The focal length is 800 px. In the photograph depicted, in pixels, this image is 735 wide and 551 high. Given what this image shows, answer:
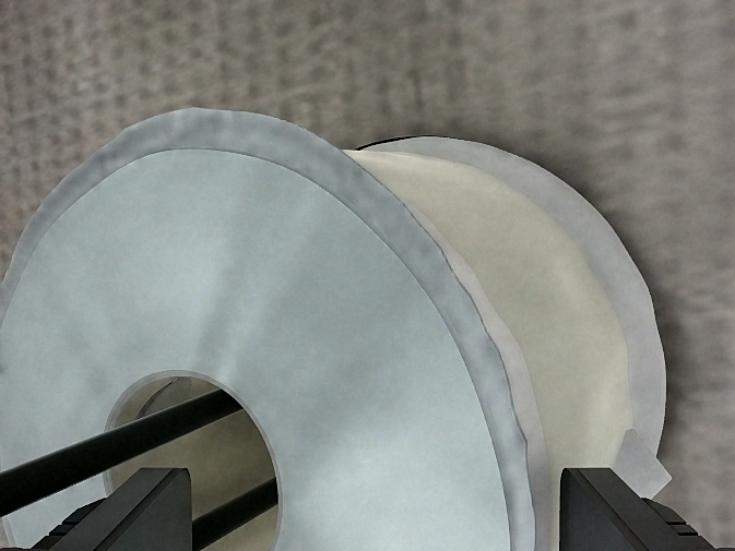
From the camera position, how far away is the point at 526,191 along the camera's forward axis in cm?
18.9

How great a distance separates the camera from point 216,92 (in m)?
0.26

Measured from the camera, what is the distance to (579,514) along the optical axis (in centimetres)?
11.4

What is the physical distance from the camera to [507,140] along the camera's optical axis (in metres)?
0.21

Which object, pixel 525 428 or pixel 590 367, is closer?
pixel 525 428

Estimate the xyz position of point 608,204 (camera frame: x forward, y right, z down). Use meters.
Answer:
(0.203, 0.062, -0.018)

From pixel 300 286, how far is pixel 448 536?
44 millimetres

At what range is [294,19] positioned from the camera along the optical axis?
0.794 feet

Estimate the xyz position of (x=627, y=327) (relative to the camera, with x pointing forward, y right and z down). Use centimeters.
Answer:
(18.1, 5.9, 1.2)

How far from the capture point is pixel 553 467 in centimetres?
13.3

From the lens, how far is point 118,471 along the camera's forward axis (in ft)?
0.52

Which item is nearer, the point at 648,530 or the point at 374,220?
the point at 648,530

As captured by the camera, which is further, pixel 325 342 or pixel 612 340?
pixel 612 340

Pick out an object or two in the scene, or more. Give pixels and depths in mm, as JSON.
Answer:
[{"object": "black toilet paper stand", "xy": [135, 435], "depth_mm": 127}]

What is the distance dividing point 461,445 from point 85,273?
0.08 metres

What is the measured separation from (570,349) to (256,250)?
0.06 meters

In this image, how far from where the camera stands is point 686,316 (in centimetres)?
19.7

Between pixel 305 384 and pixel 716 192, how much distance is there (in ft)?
0.39
